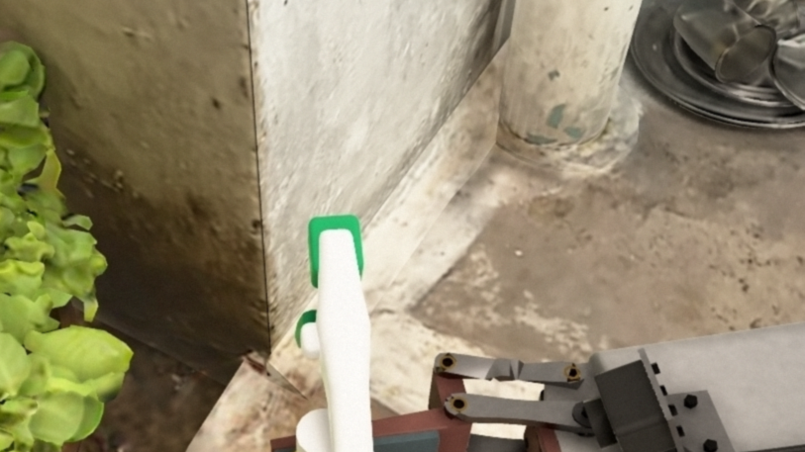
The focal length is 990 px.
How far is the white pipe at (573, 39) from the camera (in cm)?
87.3
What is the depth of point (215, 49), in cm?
55.8
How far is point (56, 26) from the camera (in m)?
0.62
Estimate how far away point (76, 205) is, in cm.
77.9
